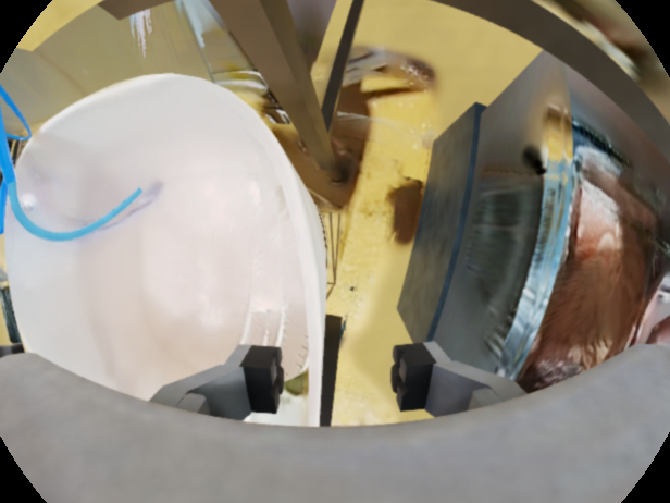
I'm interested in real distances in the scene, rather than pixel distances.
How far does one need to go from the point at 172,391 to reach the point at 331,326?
74.1 cm

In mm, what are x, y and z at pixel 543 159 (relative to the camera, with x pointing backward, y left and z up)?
(-233, -252, 112)

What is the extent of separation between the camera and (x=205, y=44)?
292 millimetres

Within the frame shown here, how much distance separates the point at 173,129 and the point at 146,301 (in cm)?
26.7

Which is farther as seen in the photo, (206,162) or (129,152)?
(206,162)

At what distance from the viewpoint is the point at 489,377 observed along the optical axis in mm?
55

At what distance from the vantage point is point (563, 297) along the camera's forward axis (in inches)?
10.24

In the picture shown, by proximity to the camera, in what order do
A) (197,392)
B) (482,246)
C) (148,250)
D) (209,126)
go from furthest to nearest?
(482,246) > (148,250) > (209,126) > (197,392)

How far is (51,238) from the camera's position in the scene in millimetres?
116

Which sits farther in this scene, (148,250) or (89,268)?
(148,250)

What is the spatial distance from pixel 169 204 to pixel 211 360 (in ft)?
0.68

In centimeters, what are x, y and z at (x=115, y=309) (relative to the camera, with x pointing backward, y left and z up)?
(-24.2, 27.5, -7.2)

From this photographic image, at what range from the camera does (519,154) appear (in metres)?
0.29

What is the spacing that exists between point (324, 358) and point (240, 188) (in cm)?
44.4

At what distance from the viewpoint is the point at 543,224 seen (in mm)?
228

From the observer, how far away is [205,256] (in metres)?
0.28

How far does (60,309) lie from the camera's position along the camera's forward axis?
0.520 ft
